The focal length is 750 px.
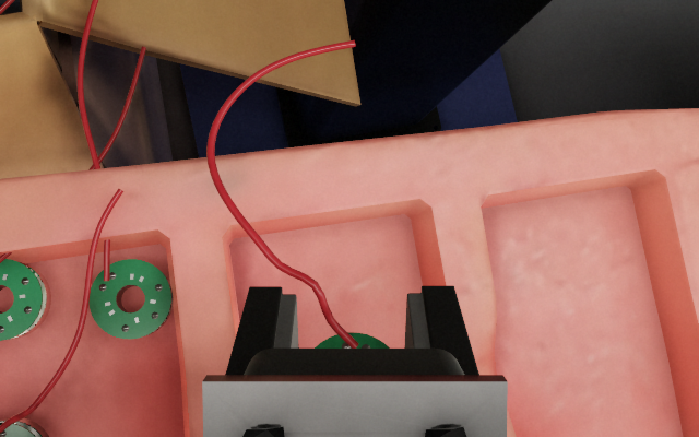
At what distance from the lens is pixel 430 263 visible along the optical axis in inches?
9.28

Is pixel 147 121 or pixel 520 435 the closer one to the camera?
pixel 520 435

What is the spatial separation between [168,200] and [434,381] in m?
0.163

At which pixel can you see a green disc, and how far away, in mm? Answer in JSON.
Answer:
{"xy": [27, 290], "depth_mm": 212}

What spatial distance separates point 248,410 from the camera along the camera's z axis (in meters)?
0.066

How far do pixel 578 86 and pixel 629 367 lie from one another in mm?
850

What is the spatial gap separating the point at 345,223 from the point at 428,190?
30 mm

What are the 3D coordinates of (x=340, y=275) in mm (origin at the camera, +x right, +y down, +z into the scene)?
(-3, 18, 240)

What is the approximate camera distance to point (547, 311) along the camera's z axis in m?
0.251

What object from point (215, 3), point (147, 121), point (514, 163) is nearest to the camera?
point (514, 163)

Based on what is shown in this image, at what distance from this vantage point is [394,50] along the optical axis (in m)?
0.618

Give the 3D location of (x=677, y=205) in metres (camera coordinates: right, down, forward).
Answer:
(0.108, -0.004, 0.245)

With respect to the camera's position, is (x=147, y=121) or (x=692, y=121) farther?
(x=147, y=121)

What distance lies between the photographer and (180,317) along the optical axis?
0.698ft

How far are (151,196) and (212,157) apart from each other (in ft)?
0.182

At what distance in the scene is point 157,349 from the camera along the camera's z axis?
22.8cm

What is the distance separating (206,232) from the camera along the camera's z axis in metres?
0.217

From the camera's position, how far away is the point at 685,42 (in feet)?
3.539
